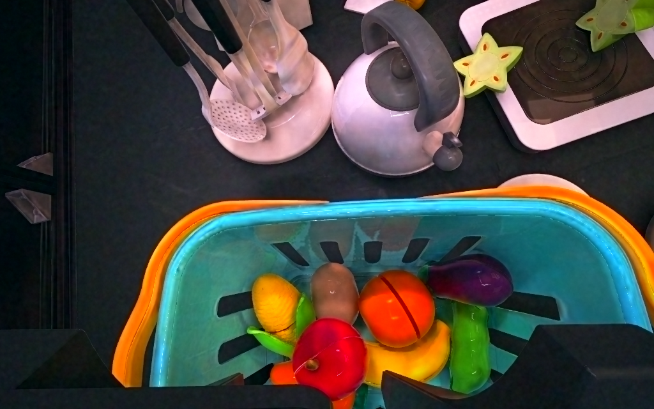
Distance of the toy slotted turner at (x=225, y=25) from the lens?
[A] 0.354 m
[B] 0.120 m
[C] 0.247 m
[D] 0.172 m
[D] 0.172 m

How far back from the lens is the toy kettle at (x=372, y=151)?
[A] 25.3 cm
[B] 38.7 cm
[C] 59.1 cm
[A] 25.3 cm

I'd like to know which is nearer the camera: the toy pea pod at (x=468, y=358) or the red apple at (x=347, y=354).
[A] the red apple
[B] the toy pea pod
[A] the red apple

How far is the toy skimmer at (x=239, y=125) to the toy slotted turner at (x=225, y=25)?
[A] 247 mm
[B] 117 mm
[B] 117 mm

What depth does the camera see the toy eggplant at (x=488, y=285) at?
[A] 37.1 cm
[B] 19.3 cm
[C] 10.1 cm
[B] 19.3 cm

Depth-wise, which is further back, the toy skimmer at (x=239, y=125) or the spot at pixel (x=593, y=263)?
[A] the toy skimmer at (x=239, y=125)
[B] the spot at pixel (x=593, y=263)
[A] the toy skimmer at (x=239, y=125)

